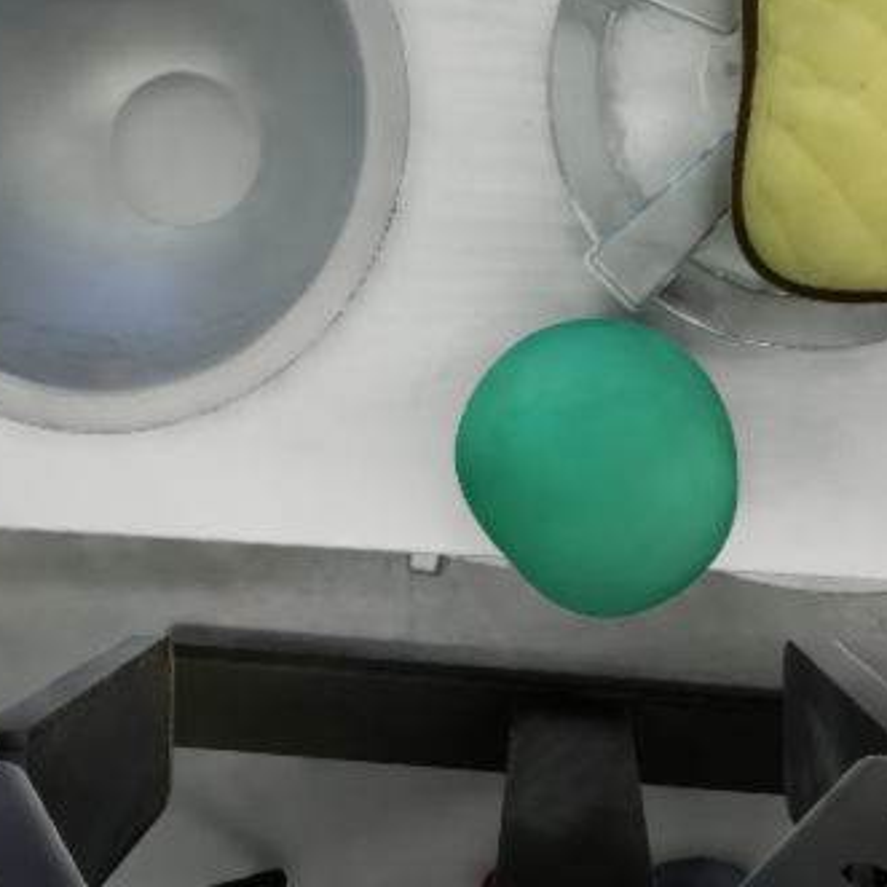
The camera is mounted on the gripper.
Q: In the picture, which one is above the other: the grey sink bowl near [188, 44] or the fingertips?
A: The grey sink bowl near [188, 44] appears above the fingertips in the picture.
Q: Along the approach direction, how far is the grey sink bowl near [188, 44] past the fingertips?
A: Something like 16.9 centimeters.
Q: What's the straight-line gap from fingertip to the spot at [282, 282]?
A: 18.1 centimeters in a straight line.
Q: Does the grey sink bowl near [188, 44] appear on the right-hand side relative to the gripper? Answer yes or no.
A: No.
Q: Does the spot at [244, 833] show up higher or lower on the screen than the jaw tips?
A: The spot at [244, 833] is lower in the frame.
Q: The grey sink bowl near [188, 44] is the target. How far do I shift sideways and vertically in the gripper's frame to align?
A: Move 10.0 centimeters left and 15.0 centimeters up.
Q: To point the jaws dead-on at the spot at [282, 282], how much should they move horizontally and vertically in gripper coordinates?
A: Move 6.5 centimeters left and 7.3 centimeters up.
